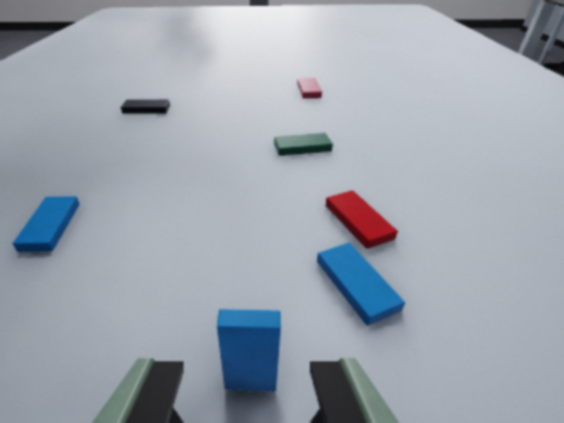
**How far away from the viewer does the red domino at pixel (357, 223) sit?**
8.3 inches

**Would the green domino at pixel (322, 144) be farther from the viewpoint than the blue domino at pixel (363, 276)? Write 1 for yes and 0 for no.**
1

**What is the distance between the camera and pixel (457, 316)?**
6.8 inches

**What's the depth of the black domino at pixel (129, 105) in this frame?**
13.1 inches

**What depth would a depth sensor at the camera report for pixel (15, 96)?**
14.3 inches

**How much more distant than pixel (268, 354) is pixel (448, 344)?**
1.6 inches

